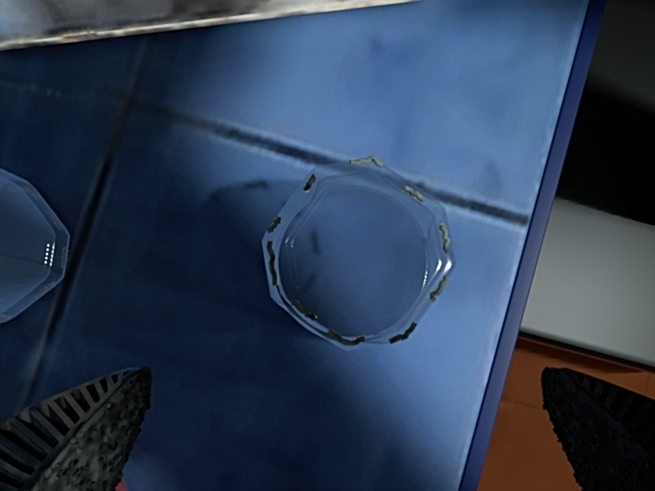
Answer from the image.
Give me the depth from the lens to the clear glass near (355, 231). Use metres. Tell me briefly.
About 0.188 metres from the camera.

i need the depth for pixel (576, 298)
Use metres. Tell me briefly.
0.818 metres, roughly.

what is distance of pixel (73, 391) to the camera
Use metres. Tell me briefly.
0.116 metres or so.

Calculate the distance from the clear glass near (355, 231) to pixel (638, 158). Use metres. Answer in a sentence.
It's about 0.806 metres.

